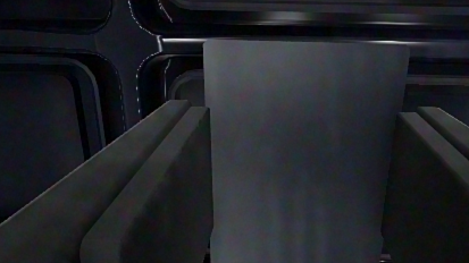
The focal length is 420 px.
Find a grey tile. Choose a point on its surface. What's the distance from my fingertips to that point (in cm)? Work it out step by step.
Where the fingertips would meet: pixel (299, 171), depth ≈ 7.2 cm
Grey tile: pixel (326, 133), depth ≈ 6.8 cm
Forward = object depth - fingertip depth = 6.8 - 7.2 = -0.4 cm
Right of the fingertips ≈ 0.4 cm
Down from the fingertips ≈ -0.6 cm
Distance = √(forward² + right² + down²) = √((-0.4)² + 0.4² + (-0.6)²) = 0.8 cm
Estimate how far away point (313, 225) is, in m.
0.075
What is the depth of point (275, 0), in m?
0.092
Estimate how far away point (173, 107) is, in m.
0.064
